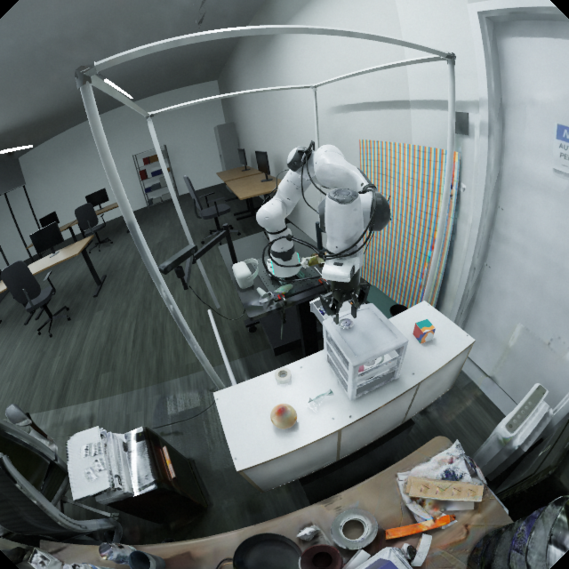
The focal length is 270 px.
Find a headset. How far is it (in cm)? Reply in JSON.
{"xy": [243, 278], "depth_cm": 136.8}
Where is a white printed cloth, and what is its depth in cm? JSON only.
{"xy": [447, 460], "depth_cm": 55.5}
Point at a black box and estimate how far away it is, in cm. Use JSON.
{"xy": [163, 468], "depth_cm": 93.4}
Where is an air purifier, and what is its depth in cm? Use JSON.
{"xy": [521, 426], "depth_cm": 73.3}
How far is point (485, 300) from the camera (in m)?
1.339
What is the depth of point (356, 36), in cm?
59.1
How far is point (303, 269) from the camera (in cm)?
146.3
